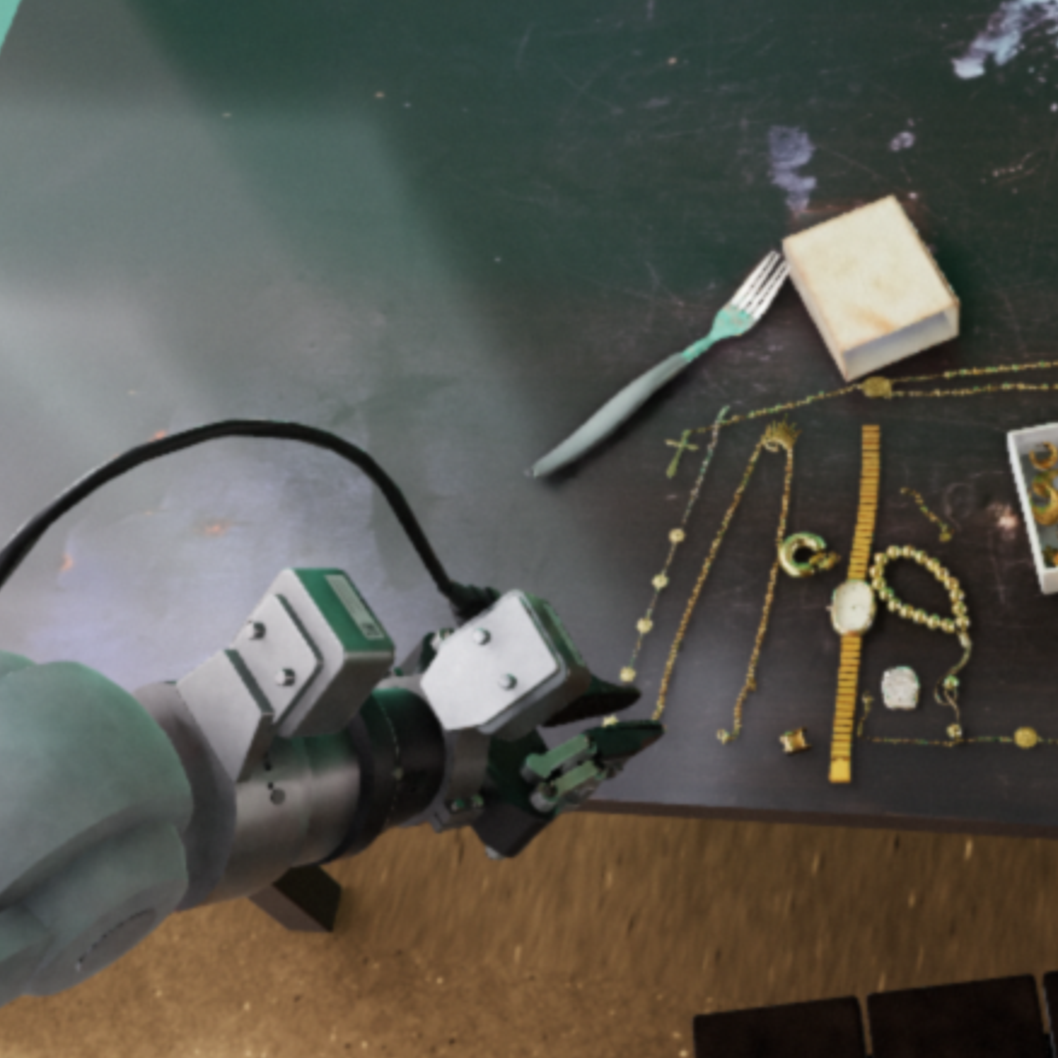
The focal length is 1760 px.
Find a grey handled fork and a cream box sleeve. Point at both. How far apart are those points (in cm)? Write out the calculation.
Grey handled fork: at (590, 433), depth ≈ 97.8 cm
Cream box sleeve: at (875, 293), depth ≈ 97.1 cm
Difference in the image plane ≈ 17.5 cm
Depth difference = 97.8 - 97.1 = 0.7 cm
Straight-line distance = √(difference in the image plane² + depth difference²) = √(17.5² + 0.7²) = 17.5 cm
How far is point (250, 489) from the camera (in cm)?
100.1
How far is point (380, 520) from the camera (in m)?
0.978
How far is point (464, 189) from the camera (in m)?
1.092
